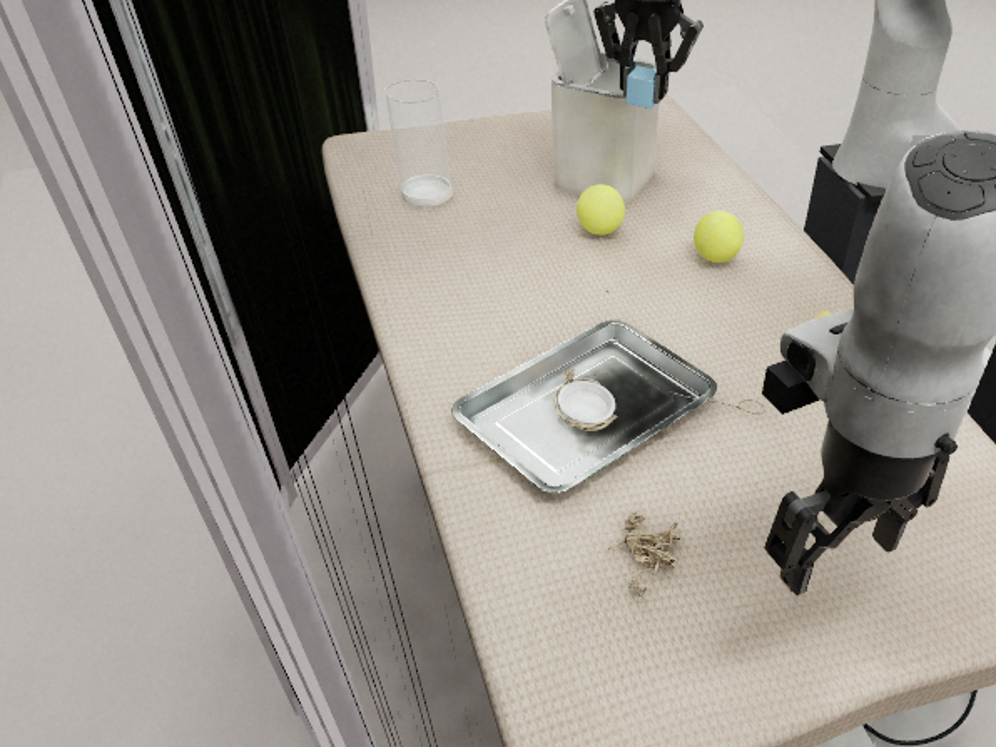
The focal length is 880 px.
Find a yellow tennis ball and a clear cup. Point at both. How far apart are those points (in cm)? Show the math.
Yellow tennis ball: at (600, 211), depth ~ 120.3 cm
Clear cup: at (410, 109), depth ~ 118.8 cm
Difference across the image ~ 28.8 cm
Depth difference = 120.3 - 118.8 = 1.5 cm
Distance = sqrt(difference across the image**2 + depth difference**2) = sqrt(28.8**2 + 1.5**2) = 28.8 cm
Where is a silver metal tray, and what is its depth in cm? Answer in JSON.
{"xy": [642, 410], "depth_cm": 99.4}
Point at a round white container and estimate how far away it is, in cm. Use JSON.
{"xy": [590, 405], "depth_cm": 99.0}
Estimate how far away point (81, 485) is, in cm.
178.4
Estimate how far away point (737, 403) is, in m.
1.011
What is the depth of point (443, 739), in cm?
143.1
